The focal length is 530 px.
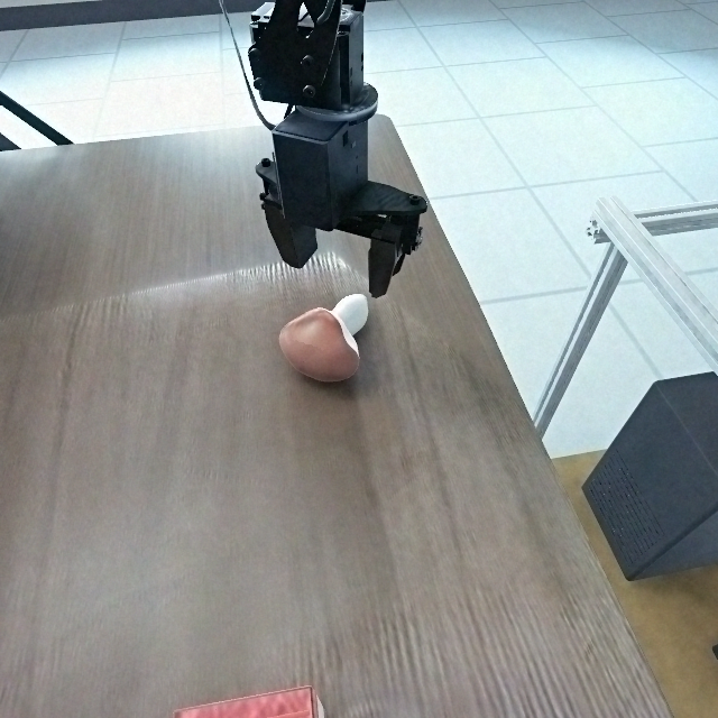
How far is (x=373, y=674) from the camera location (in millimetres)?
247

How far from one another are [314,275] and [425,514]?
0.707ft

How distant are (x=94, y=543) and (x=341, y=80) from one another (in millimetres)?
269

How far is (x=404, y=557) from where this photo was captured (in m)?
0.28

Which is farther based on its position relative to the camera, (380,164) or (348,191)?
(380,164)

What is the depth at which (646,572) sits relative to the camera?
2.505 feet

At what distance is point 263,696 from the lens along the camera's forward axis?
177 mm

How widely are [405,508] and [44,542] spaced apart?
20.0 centimetres

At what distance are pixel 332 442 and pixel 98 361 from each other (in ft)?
0.59

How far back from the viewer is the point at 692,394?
2.121 feet

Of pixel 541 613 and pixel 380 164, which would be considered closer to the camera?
pixel 541 613

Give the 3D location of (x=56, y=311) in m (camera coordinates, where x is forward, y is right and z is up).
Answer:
(0.404, -0.232, 0.037)

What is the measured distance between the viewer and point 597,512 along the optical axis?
2.773 feet

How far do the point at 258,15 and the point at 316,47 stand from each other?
0.03 meters

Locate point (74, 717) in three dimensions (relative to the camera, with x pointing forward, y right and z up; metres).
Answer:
(0.238, -0.129, -0.162)

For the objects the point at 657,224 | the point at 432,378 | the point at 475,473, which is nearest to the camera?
the point at 475,473

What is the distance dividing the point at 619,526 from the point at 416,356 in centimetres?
60.0

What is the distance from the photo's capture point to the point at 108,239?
0.46 m

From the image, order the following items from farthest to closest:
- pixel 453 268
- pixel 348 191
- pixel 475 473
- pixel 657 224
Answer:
pixel 657 224 → pixel 453 268 → pixel 475 473 → pixel 348 191

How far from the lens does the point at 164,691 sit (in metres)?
0.24

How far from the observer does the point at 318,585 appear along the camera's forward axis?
273 mm

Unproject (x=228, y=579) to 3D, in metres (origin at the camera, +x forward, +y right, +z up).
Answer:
(0.275, -0.068, -0.115)

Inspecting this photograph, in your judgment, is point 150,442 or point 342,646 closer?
point 342,646
